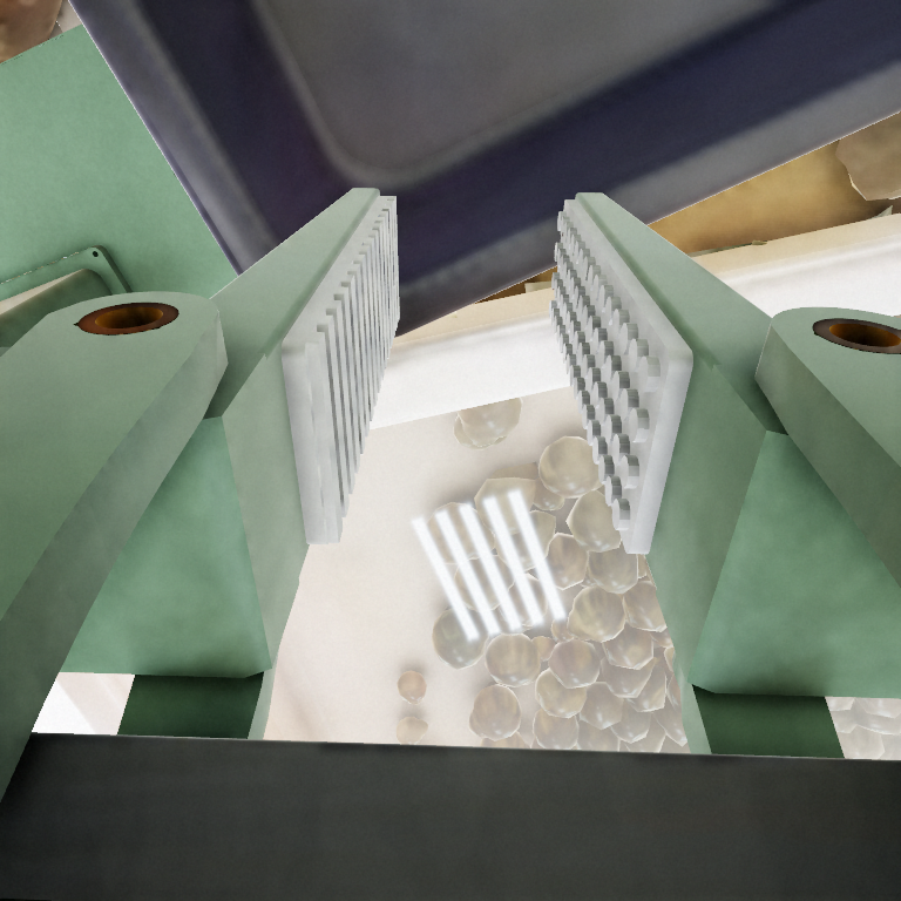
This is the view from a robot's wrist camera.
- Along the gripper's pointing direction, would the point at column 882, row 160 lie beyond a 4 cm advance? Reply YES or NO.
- YES
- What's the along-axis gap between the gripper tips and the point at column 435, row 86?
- 11.2 cm
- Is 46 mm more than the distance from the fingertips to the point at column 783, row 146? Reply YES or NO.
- NO
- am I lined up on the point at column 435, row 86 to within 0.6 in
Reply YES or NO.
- NO
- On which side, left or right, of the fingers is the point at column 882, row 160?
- right
